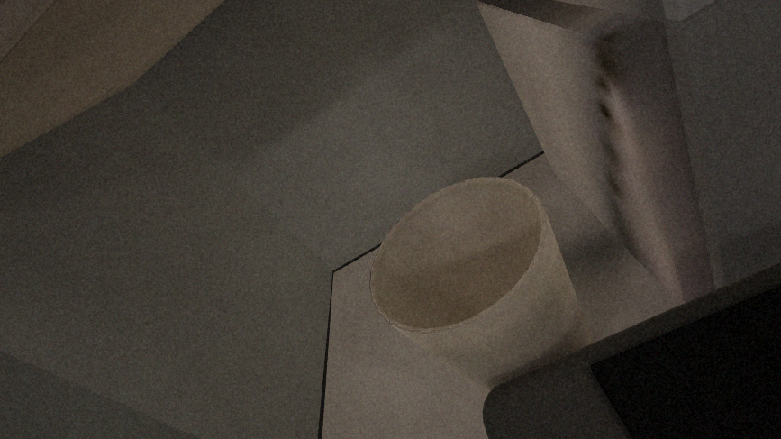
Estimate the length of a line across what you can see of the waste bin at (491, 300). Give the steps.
Actual span ~ 21.0 cm
Edges: (393, 327), (558, 245)
Span in pixels = sqrt((558 - 393)**2 + (327 - 245)**2) = 184 px
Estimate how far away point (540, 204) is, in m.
0.431
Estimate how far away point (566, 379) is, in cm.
38.5
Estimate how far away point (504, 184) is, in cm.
50.1
